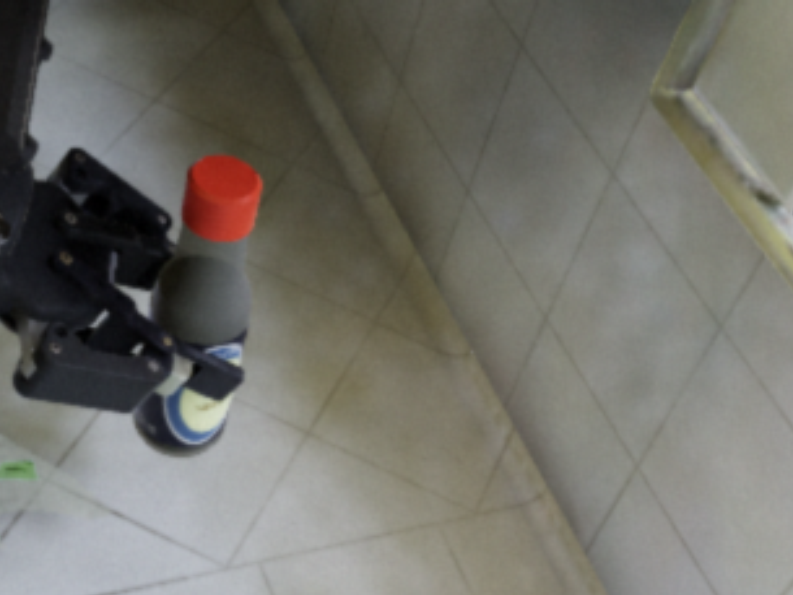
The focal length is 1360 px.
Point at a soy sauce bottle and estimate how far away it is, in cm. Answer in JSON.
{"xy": [201, 284], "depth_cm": 60.3}
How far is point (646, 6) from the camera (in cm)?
65.6
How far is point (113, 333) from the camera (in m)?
0.60
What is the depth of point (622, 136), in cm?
68.8
